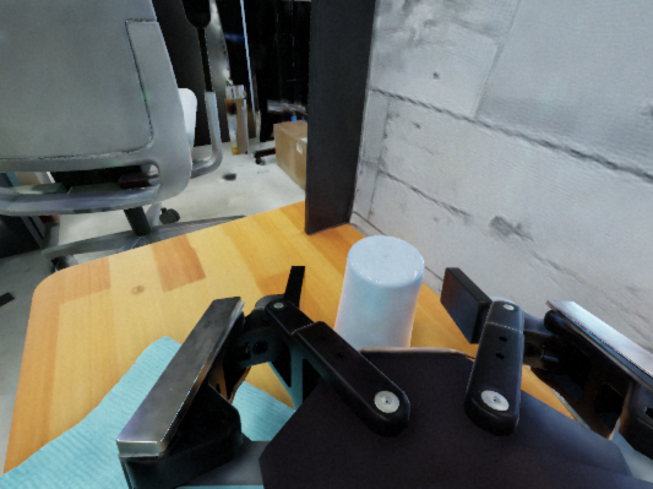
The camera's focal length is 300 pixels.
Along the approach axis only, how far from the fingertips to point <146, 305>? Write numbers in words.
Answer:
twenty-five millimetres
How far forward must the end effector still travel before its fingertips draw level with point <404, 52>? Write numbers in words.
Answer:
sixty millimetres
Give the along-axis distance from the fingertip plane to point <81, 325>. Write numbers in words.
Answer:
nine millimetres
